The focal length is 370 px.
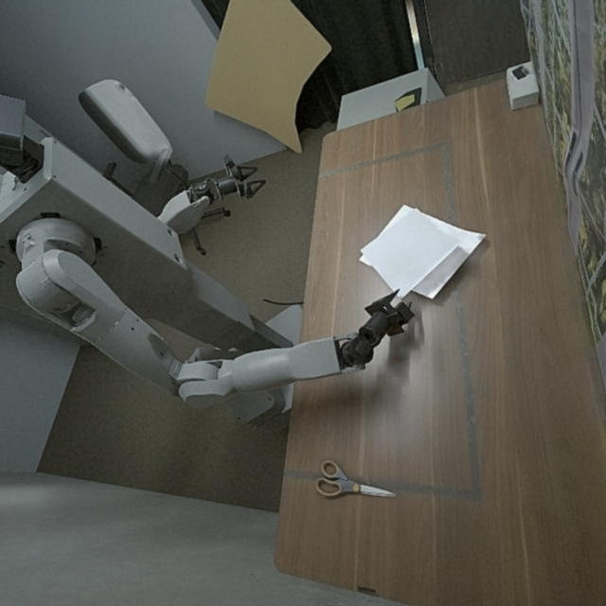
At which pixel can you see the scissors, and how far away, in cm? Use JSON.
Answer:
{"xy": [351, 486], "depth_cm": 92.0}

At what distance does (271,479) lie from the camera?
1940 millimetres

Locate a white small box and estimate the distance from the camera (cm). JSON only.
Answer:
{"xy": [522, 76], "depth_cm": 113.9}

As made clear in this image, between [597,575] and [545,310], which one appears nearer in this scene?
[597,575]

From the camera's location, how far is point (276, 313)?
2366 mm

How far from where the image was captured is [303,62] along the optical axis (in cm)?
223.6

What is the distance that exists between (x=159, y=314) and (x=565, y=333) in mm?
1118

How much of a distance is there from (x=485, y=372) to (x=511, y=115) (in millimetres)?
821

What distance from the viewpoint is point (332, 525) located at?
0.914m

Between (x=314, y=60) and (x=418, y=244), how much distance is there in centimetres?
170.8

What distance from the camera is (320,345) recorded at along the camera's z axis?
0.898 metres

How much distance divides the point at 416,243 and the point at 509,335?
370 mm

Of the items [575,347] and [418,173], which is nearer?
[575,347]

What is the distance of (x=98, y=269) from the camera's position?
98.3cm

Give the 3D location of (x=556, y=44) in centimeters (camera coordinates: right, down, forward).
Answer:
(42.9, -43.9, 63.2)

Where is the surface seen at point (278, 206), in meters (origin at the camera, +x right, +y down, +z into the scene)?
(-0.179, -0.711, 2.757)

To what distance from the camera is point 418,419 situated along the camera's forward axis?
36.31 inches

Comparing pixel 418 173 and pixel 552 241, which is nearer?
pixel 552 241

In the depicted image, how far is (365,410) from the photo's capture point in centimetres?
99.1

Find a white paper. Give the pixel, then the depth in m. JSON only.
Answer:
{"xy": [418, 253], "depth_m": 1.102}
